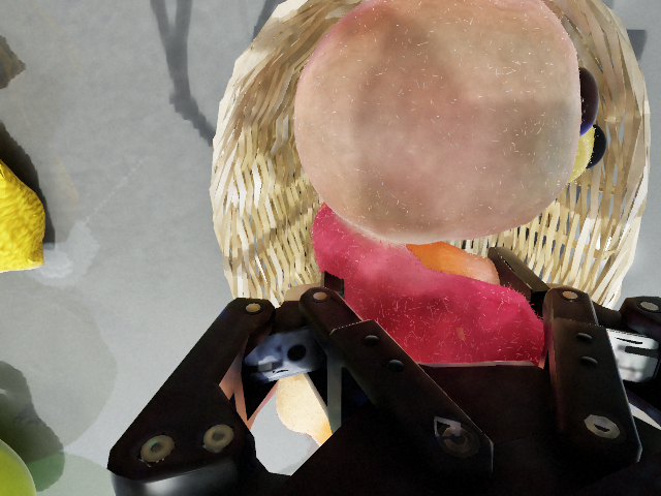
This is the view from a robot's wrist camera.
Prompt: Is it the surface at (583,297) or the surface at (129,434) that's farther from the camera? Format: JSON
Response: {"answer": "surface at (583,297)"}

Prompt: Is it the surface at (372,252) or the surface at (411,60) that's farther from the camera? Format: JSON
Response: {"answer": "surface at (372,252)"}

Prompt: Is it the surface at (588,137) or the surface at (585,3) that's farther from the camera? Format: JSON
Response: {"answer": "surface at (588,137)"}

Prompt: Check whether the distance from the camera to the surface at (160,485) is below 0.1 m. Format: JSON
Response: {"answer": true}

